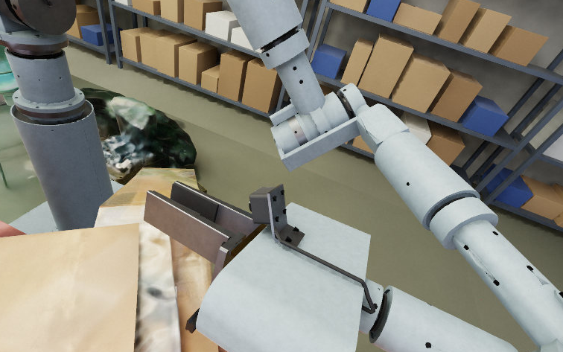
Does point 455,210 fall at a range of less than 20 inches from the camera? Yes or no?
yes
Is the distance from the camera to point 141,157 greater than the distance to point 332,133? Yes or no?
yes
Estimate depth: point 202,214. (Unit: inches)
about 9.7 inches
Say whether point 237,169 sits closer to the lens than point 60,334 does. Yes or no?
no
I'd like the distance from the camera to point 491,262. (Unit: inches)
about 7.5 inches
